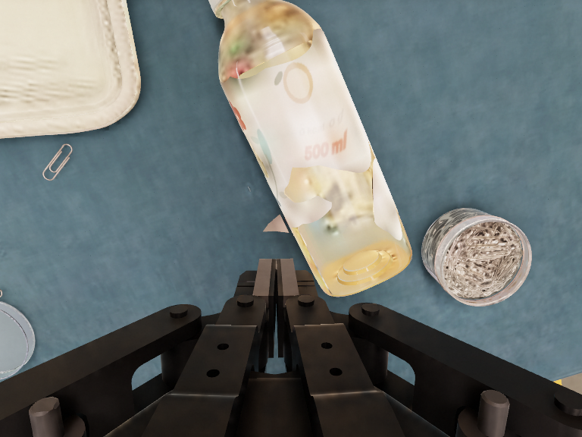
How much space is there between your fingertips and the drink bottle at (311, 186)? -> About 66 mm.
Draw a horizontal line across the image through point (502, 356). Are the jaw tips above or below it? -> Above.
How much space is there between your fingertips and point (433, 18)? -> About 198 mm.
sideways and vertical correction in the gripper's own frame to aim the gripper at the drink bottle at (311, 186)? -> Right: 18 mm and up: 31 mm.
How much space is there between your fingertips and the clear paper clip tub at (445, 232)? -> About 144 mm.
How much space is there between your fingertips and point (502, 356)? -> About 242 mm.
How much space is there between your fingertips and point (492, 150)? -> About 194 mm.
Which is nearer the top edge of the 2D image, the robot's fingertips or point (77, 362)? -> The robot's fingertips.
